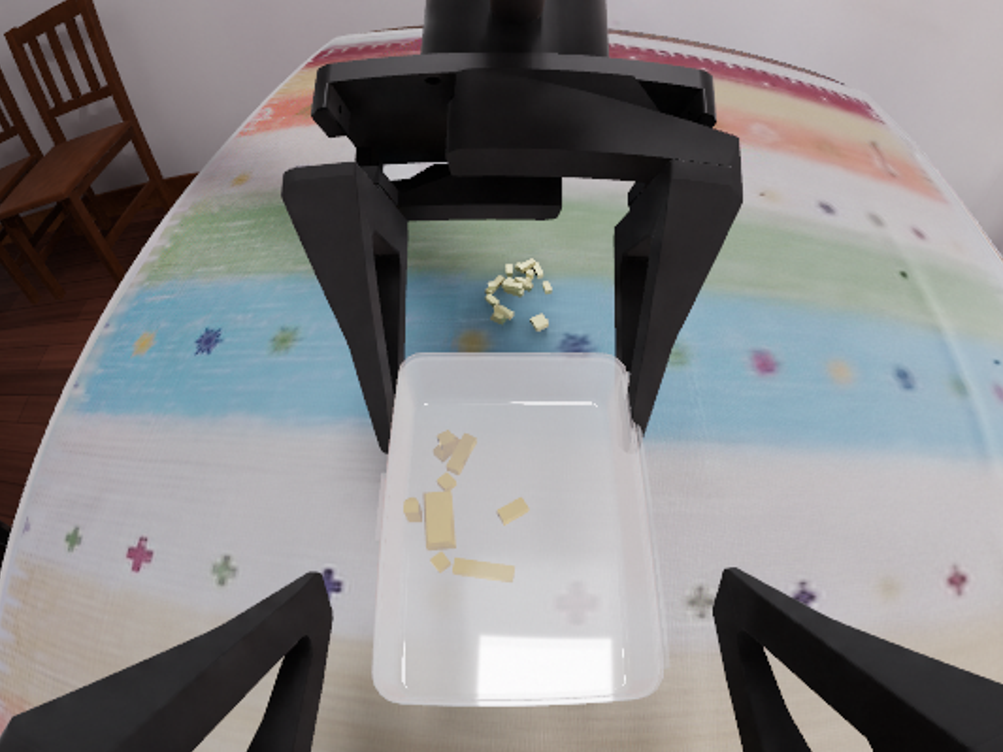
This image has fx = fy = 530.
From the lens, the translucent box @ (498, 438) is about 13.5cm away.
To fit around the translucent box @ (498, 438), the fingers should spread 6.7cm.
